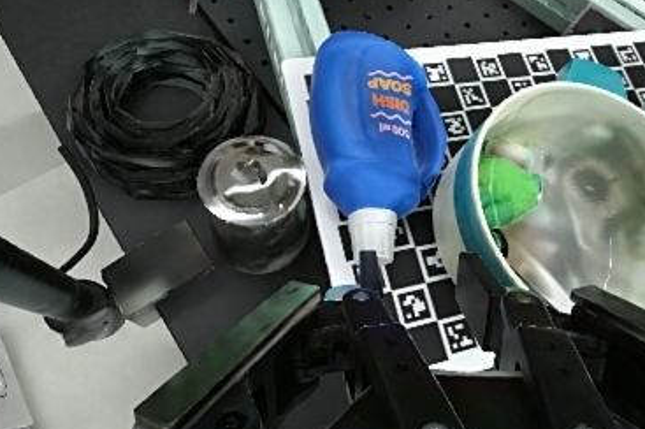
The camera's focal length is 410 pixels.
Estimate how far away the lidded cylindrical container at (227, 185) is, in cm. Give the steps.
Physical size: about 5.5 cm
Edge pixels: (196, 181), (305, 181)
Apparent size = 305 - 196 = 109 px
Distance from the camera = focal length * physical size / apparent size = 410 * 5.5 / 109 = 20.7 cm
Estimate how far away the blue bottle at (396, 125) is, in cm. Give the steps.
Physical size: about 7.4 cm
Edge pixels: (309, 125), (444, 125)
Apparent size = 444 - 309 = 135 px
Distance from the camera = focal length * physical size / apparent size = 410 * 7.4 / 135 = 22.5 cm
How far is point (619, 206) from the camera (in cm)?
24.5
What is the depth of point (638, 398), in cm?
11.1
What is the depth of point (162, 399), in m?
0.078
